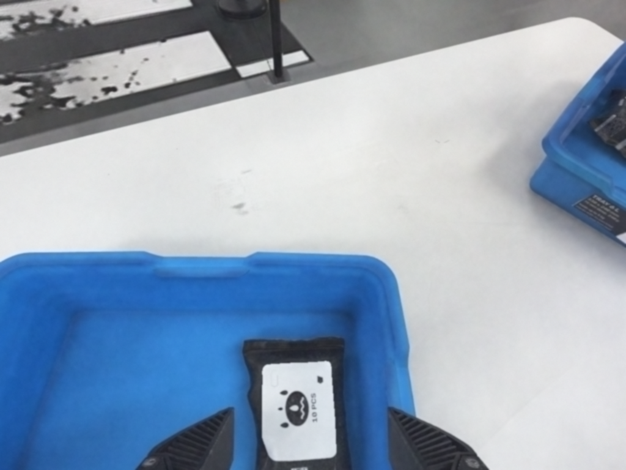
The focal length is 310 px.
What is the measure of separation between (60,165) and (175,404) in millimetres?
328

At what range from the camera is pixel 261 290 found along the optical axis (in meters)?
0.278

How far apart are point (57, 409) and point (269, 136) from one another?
1.188 feet

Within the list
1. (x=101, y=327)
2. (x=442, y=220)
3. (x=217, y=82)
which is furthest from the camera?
(x=217, y=82)

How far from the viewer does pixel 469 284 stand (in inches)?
13.12

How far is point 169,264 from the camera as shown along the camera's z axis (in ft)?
0.839

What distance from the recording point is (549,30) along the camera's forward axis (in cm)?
60.4

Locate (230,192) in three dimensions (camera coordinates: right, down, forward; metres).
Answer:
(-0.101, -0.052, 0.379)

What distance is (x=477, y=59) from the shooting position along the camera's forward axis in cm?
54.4

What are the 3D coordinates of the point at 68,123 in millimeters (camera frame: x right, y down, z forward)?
(-1146, -519, 1451)

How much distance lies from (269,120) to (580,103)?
388 mm

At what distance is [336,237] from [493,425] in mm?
224

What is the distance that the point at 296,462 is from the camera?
22.2 centimetres

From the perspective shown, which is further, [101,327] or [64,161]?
[64,161]

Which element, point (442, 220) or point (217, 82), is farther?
point (217, 82)

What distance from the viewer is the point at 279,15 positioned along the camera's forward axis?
141.2 cm

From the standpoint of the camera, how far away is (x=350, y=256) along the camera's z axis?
0.256 m
